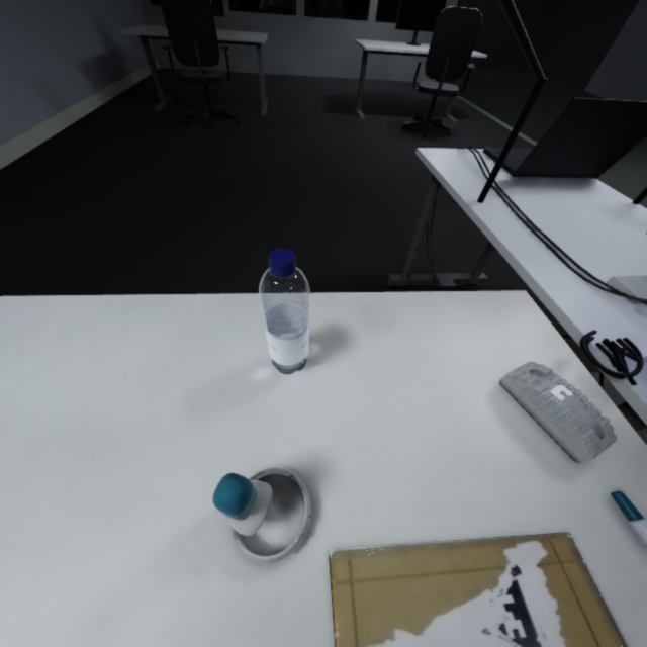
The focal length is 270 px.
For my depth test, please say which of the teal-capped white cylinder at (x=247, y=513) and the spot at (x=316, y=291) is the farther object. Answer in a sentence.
The farther one is the spot at (x=316, y=291).
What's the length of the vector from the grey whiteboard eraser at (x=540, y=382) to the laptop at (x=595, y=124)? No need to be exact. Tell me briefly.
Looks like 94 cm.
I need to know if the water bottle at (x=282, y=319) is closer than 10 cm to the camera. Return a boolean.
False
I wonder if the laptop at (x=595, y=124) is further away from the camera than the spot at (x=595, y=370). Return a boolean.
False
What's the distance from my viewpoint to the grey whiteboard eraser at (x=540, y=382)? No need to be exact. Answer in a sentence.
The camera is 41 cm from the grey whiteboard eraser at (x=540, y=382).
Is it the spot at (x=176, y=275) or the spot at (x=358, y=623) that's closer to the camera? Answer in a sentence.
The spot at (x=358, y=623) is in front.
